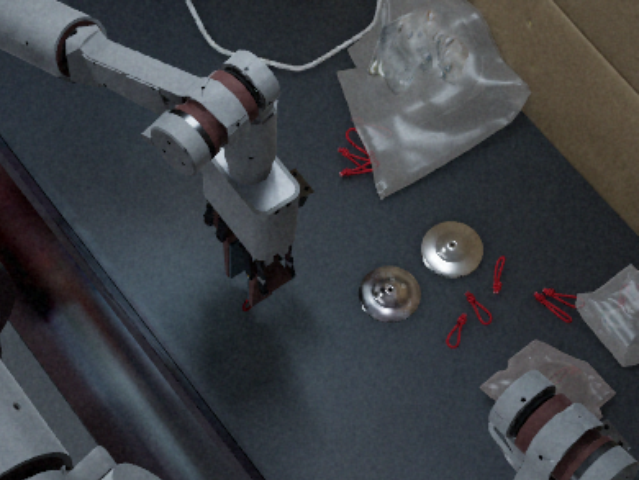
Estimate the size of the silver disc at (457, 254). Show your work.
Real size: about 5.3 cm
Edge pixels: (431, 227), (473, 270)
Size in the image = sqrt((473 - 431)^2 + (270 - 227)^2) = 60 px
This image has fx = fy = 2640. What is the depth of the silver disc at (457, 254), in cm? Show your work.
Distance = focal length * real size / size in the image = 2640 * 5.3 / 60 = 233.2 cm
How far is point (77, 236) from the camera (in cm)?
228.8
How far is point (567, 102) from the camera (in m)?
2.255
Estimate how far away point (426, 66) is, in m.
2.323
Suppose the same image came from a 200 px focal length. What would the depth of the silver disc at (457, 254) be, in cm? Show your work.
Distance = focal length * real size / size in the image = 200 * 5.3 / 60 = 17.7 cm
